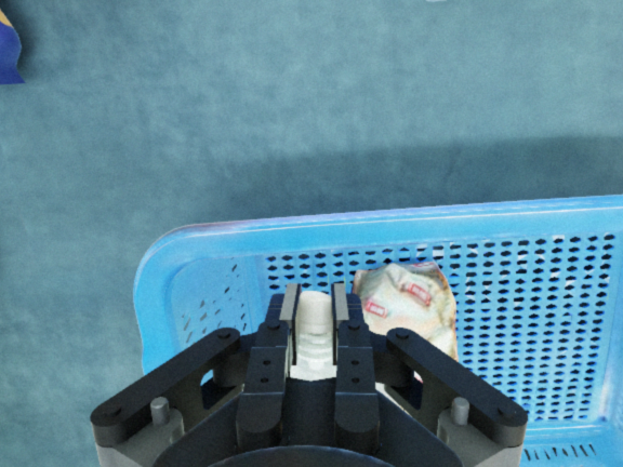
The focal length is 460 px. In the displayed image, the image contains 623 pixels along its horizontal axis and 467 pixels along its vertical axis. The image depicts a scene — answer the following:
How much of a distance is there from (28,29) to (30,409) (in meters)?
0.298

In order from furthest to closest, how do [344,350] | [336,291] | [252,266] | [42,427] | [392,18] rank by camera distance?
[42,427], [252,266], [392,18], [336,291], [344,350]

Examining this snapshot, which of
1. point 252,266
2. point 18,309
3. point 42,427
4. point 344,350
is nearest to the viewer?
point 344,350

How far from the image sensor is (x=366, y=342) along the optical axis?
16.8 cm

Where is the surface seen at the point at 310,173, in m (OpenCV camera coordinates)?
(0.000, -0.041, 0.313)

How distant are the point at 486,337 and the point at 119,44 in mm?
327

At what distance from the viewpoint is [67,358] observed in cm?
37.2

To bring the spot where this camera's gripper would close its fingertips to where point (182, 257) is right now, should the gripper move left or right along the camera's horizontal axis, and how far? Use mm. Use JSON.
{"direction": "left", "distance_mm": 64}

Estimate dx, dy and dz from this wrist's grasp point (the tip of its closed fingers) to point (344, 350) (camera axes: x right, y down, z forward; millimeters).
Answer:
(9, 4, -63)

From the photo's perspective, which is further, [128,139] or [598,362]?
[598,362]

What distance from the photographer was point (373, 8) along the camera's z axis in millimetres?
276

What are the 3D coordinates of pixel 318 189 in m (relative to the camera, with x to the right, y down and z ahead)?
(0.005, -0.030, 0.316)

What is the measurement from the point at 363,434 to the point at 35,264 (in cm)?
31.6

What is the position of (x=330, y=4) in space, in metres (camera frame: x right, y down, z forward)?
(0.012, -0.139, 0.277)

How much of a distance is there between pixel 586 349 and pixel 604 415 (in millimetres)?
68

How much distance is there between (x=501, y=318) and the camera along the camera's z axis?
1.133 ft

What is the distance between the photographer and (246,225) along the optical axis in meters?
0.216

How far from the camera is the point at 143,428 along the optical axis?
0.140 metres

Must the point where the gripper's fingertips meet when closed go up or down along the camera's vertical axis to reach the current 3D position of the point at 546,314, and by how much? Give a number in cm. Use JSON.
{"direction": "down", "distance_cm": 2.5}

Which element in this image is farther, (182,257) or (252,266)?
(252,266)

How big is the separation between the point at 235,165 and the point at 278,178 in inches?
1.20

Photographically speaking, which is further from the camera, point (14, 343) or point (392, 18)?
point (14, 343)

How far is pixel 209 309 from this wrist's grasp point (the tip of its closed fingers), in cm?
8.8

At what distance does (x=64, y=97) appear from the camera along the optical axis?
0.991 feet

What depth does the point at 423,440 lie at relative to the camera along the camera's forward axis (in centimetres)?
12.4

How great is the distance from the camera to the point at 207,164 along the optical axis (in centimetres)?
31.4

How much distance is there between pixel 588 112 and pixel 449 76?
96 millimetres
